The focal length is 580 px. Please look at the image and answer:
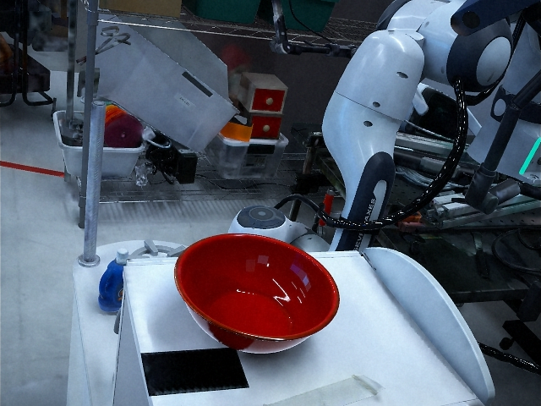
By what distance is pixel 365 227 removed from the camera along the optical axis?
0.782 m

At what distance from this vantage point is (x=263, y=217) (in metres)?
0.833

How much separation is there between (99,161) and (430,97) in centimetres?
72.0

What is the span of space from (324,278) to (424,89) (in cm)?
78.0

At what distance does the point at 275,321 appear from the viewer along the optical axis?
57.9 cm

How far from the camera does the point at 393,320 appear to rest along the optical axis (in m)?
0.627

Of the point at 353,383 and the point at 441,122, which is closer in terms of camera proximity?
the point at 353,383

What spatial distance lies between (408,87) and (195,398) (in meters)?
0.520

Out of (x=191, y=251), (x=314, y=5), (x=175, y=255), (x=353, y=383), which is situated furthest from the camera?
(x=314, y=5)

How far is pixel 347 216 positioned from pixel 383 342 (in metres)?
0.250

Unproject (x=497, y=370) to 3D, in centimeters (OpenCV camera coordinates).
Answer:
(72.6, 53.7, 185.5)

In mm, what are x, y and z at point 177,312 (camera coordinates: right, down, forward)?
(-91, 107, 565)

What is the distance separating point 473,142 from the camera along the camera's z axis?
1151 mm

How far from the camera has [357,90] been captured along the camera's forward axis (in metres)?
0.801

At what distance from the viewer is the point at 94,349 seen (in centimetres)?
100.4

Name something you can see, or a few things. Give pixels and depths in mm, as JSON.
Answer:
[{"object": "red bowl", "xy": [248, 269], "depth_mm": 615}]

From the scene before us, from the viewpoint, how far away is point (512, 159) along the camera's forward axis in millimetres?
1082

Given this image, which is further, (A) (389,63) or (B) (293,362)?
(A) (389,63)
